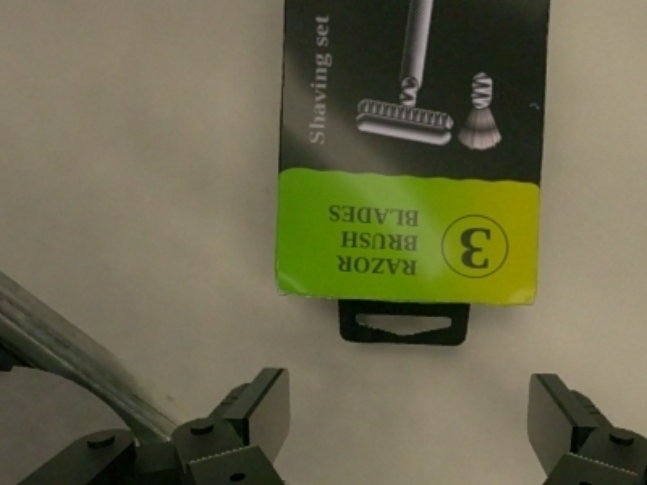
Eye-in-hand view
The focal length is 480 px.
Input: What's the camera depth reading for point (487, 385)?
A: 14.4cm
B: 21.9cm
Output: B: 21.9cm
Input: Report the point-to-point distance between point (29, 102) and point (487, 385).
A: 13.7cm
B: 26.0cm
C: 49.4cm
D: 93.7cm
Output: B: 26.0cm
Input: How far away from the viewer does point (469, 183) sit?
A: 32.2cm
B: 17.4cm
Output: B: 17.4cm
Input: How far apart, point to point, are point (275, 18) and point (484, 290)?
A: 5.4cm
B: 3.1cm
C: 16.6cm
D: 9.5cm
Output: C: 16.6cm
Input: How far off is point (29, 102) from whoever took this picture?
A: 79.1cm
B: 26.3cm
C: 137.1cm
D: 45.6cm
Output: B: 26.3cm
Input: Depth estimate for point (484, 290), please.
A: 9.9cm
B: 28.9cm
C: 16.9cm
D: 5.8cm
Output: C: 16.9cm
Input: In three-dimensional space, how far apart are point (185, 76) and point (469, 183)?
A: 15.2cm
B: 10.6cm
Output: A: 15.2cm
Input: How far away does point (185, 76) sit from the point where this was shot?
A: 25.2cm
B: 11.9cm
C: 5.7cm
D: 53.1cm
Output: A: 25.2cm
